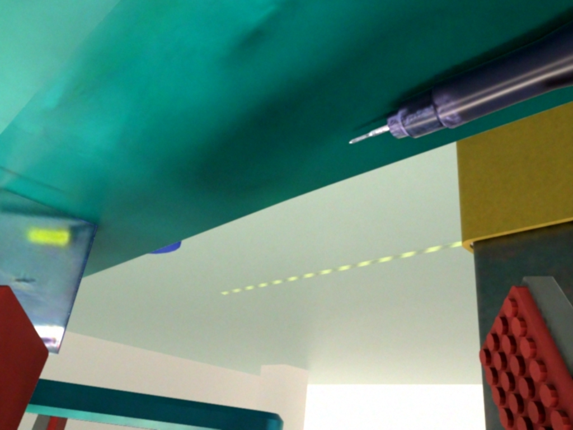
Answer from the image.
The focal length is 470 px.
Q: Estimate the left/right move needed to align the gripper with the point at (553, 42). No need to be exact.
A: Right 6 inches.
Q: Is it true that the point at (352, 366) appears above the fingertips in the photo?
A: No.
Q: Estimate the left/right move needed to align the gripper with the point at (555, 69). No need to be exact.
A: Right 6 inches.
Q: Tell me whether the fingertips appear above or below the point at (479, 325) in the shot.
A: Above.
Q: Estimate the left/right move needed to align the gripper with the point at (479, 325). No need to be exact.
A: Right 8 inches.
